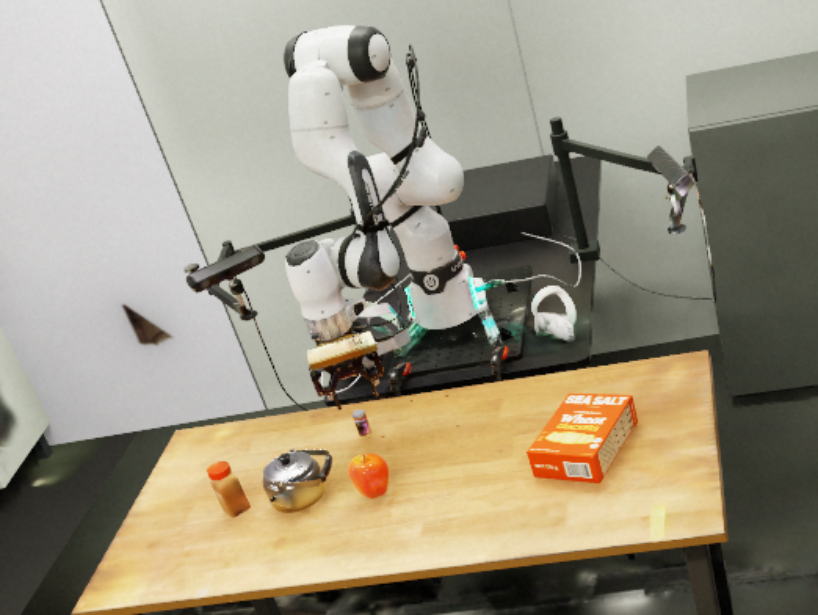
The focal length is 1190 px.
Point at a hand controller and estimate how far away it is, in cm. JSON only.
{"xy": [561, 327], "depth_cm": 259.7}
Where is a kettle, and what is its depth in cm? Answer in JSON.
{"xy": [285, 493], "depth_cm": 225.4}
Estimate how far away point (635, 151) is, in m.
3.703
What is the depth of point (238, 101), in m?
3.670
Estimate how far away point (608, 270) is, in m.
3.934
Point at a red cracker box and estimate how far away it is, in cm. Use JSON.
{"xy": [577, 454], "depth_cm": 213.4}
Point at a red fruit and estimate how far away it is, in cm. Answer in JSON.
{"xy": [372, 473], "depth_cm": 222.1}
